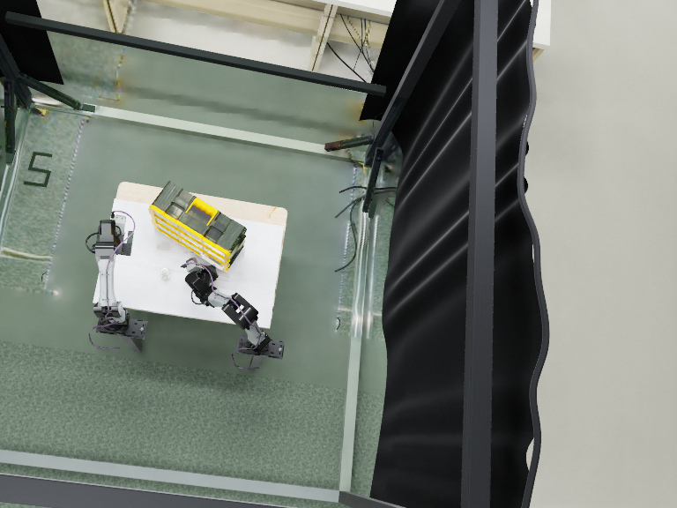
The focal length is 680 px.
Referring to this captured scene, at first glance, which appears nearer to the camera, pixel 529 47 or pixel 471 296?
pixel 471 296

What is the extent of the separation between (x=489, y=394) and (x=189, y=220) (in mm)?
1583

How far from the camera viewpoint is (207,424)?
3607mm

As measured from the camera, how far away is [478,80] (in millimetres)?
2123

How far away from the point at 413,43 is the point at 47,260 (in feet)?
7.367

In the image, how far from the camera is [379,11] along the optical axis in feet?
11.981

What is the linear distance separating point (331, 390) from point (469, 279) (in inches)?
77.44

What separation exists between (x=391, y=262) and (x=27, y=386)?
2017 mm

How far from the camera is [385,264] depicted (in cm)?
402.6

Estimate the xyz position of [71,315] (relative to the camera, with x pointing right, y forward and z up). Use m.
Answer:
(-1.423, 3.646, -0.327)

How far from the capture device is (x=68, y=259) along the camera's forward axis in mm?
3724

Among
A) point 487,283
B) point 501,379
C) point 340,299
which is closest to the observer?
point 487,283

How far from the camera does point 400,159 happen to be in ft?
13.892

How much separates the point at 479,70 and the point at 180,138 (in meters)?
2.345

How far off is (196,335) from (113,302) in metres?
1.172

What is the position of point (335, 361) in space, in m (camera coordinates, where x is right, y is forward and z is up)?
(-0.017, 3.815, -0.598)

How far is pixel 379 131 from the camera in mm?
3752

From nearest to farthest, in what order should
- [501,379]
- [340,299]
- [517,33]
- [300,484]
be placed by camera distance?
[501,379], [517,33], [300,484], [340,299]

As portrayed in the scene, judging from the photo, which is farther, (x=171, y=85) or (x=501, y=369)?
(x=171, y=85)

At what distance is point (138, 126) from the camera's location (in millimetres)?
4005

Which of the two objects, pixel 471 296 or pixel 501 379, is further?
pixel 501 379

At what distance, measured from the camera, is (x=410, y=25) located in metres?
3.154

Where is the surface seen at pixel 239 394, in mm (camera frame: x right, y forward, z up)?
(-534, 3677, -757)
